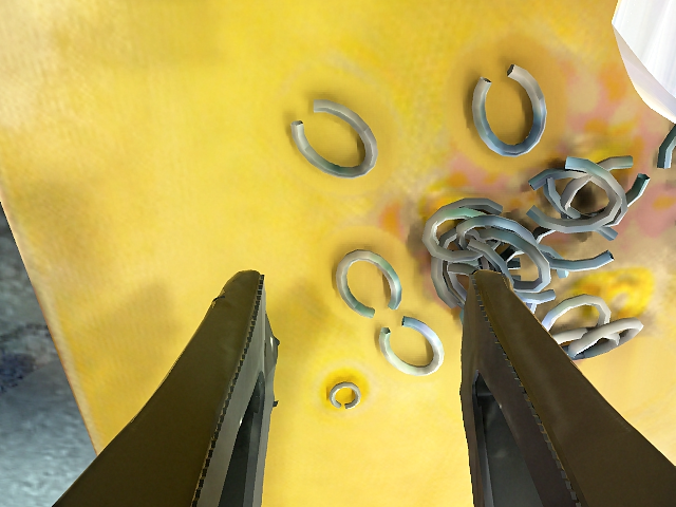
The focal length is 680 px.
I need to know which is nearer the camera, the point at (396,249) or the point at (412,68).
That's the point at (412,68).
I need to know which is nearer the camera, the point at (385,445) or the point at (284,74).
That's the point at (284,74).
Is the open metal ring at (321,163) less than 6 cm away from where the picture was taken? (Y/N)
N
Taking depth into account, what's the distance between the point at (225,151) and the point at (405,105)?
The distance is about 3.8 cm.
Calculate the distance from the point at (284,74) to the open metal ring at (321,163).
Around 1.9 cm.
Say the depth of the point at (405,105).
13.6 cm or so.
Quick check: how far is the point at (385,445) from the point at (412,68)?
It comes to 10.6 cm.
